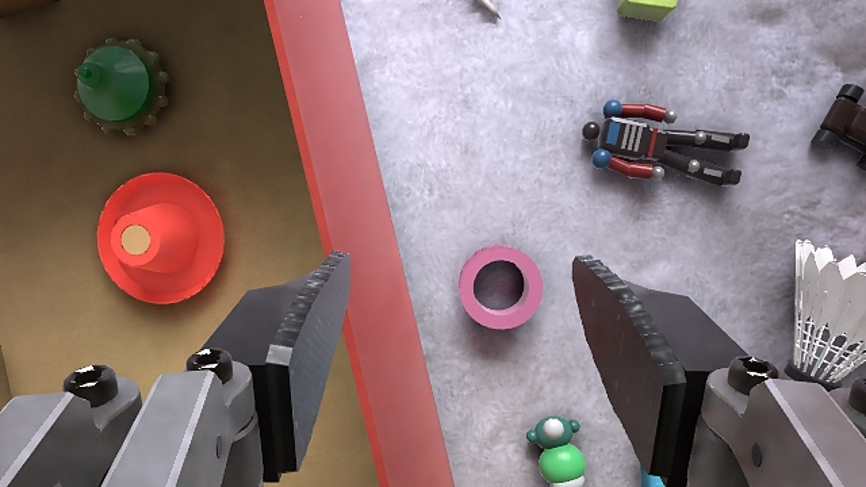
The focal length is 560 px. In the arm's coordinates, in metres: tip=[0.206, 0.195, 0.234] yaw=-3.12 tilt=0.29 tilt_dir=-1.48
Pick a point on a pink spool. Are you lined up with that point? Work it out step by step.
Pink spool: pixel (471, 264)
Where the gripper would land: (452, 248)
Error right in the image ~ 0.009 m
Error up in the image ~ -0.007 m
Image right, in the arm's axes = (cos(yaw), sin(yaw)) = (cos(-3.12), sin(-3.12)) = (-1.000, -0.022)
Image up, in the arm's axes = (-sin(yaw), cos(yaw)) = (0.022, -1.000)
Move = error right * image right + error up * image up = 0.009 * (-1.000, -0.022) + (-0.007) * (0.022, -1.000) = (-0.009, 0.007) m
Target = tip + move = (0.206, 0.195) + (-0.009, 0.007) = (0.197, 0.202) m
Length of the move = sqrt((-0.009)**2 + 0.007**2) = 0.011 m
Lined up (within 0.02 m)? 0.011 < 0.02, so yes
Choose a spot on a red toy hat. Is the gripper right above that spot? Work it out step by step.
Red toy hat: pixel (158, 242)
Where the gripper would land: (452, 248)
Error right in the image ~ -0.138 m
Error up in the image ~ 0.003 m
Image right, in the arm's axes = (cos(yaw), sin(yaw)) = (cos(-3.12), sin(-3.12)) = (-1.000, -0.022)
Image up, in the arm's axes = (-sin(yaw), cos(yaw)) = (0.022, -1.000)
Move = error right * image right + error up * image up = -0.138 * (-1.000, -0.022) + 0.003 * (0.022, -1.000) = (0.138, 0.000) m
Target = tip + move = (0.206, 0.195) + (0.138, 0.000) = (0.344, 0.195) m
Length of the move = sqrt(0.138**2 + 0.000**2) = 0.138 m
Lined up (within 0.02 m)? 0.138 >= 0.02, so no
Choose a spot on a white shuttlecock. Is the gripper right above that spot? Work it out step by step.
White shuttlecock: pixel (830, 295)
Where the gripper would land: (452, 248)
Error right in the image ~ 0.172 m
Error up in the image ~ -0.018 m
Image right, in the arm's axes = (cos(yaw), sin(yaw)) = (cos(-3.12), sin(-3.12)) = (-1.000, -0.022)
Image up, in the arm's axes = (-sin(yaw), cos(yaw)) = (0.022, -1.000)
Move = error right * image right + error up * image up = 0.172 * (-1.000, -0.022) + (-0.018) * (0.022, -1.000) = (-0.172, 0.014) m
Target = tip + move = (0.206, 0.195) + (-0.172, 0.014) = (0.034, 0.209) m
Length of the move = sqrt((-0.172)**2 + 0.014**2) = 0.173 m
Lined up (within 0.02 m)? 0.173 >= 0.02, so no
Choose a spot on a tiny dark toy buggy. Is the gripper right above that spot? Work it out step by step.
Tiny dark toy buggy: pixel (838, 121)
Where the gripper would land: (452, 248)
Error right in the image ~ 0.193 m
Error up in the image ~ 0.067 m
Image right, in the arm's axes = (cos(yaw), sin(yaw)) = (cos(-3.12), sin(-3.12)) = (-1.000, -0.022)
Image up, in the arm's axes = (-sin(yaw), cos(yaw)) = (0.022, -1.000)
Move = error right * image right + error up * image up = 0.193 * (-1.000, -0.022) + 0.067 * (0.022, -1.000) = (-0.192, -0.071) m
Target = tip + move = (0.206, 0.195) + (-0.192, -0.071) = (0.014, 0.124) m
Length of the move = sqrt((-0.192)**2 + (-0.071)**2) = 0.205 m
Lined up (within 0.02 m)? 0.205 >= 0.02, so no
